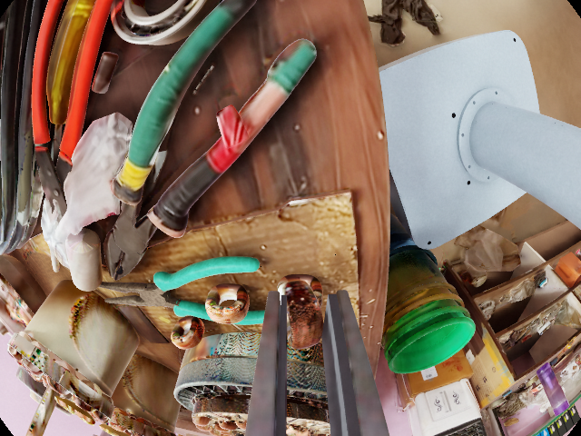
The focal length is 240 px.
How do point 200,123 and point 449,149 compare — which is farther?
point 449,149

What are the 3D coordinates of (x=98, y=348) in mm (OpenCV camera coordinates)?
(-167, 113, 142)

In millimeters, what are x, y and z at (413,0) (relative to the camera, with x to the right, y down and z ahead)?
(426, -753, 521)

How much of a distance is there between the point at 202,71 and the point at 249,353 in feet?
0.616

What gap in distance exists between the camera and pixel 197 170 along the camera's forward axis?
10.4 centimetres

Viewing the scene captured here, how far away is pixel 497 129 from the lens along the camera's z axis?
0.349m

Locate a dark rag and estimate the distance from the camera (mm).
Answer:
(390, 34), 597 mm

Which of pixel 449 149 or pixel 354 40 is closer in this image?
pixel 354 40

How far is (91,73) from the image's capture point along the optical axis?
0.258ft

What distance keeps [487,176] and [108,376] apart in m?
0.812

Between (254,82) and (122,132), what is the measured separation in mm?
70

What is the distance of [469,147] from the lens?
458mm

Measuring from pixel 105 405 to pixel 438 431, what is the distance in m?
1.131

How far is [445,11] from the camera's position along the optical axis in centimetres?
53.3

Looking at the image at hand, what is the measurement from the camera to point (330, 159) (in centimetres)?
11.9

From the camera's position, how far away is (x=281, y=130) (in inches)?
4.41

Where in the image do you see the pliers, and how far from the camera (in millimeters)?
(165, 102), 87 millimeters

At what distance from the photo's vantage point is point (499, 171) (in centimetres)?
38.4

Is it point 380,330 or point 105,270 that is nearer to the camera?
point 105,270
